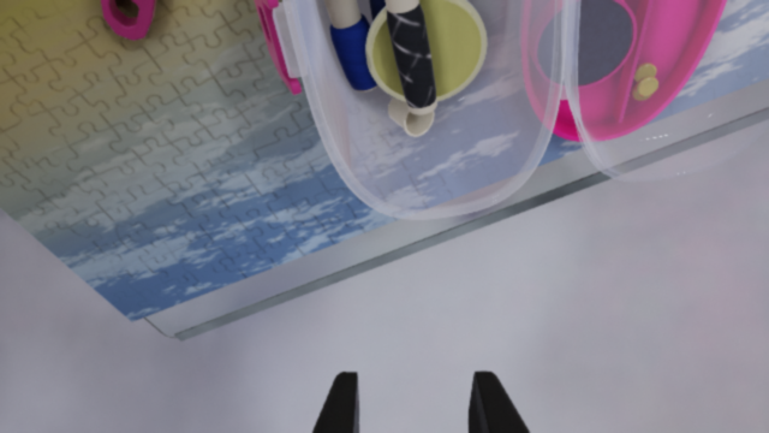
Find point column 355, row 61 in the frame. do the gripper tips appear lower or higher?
Lower.
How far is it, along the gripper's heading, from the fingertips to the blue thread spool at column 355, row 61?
0.168 m.
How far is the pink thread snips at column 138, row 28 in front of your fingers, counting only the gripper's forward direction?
0.169 m.
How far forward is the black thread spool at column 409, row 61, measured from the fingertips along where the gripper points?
0.154 m.
